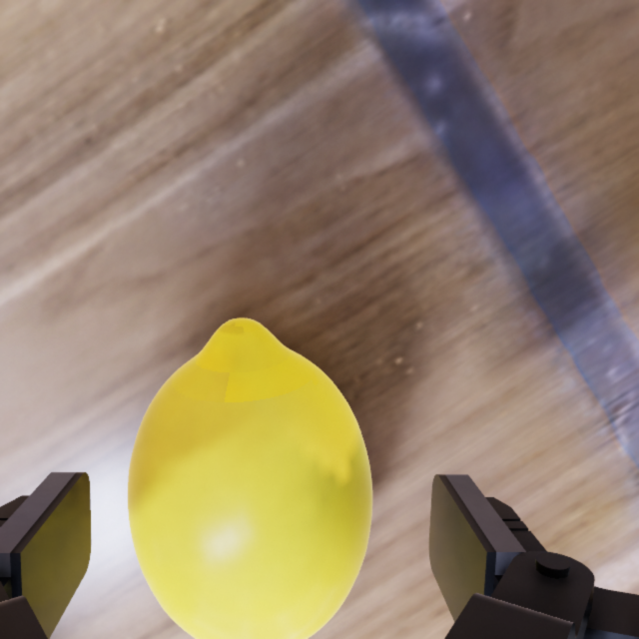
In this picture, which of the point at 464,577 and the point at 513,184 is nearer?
the point at 464,577

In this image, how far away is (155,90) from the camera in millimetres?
175

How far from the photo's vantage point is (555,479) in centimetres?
19.9

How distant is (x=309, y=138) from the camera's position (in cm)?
17.9

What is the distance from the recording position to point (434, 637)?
0.671 feet

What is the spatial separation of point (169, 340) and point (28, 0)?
9.5cm

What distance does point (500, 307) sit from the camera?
189mm

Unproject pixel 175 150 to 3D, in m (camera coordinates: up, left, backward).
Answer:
(0.045, 0.039, -0.178)

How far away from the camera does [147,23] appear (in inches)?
6.79

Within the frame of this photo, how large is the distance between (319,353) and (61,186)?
83mm

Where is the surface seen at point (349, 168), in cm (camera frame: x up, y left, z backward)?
(4.1, -0.8, -18.1)

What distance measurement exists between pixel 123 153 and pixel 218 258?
0.037 metres

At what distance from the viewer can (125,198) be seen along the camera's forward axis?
17.9 cm

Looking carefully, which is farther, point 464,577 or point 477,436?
point 477,436

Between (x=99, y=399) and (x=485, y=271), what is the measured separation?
115mm

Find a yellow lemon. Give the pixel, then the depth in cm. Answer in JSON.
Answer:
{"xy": [225, 528], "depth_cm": 13.3}

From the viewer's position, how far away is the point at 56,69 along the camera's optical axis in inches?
6.80

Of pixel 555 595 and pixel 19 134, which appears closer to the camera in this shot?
pixel 555 595
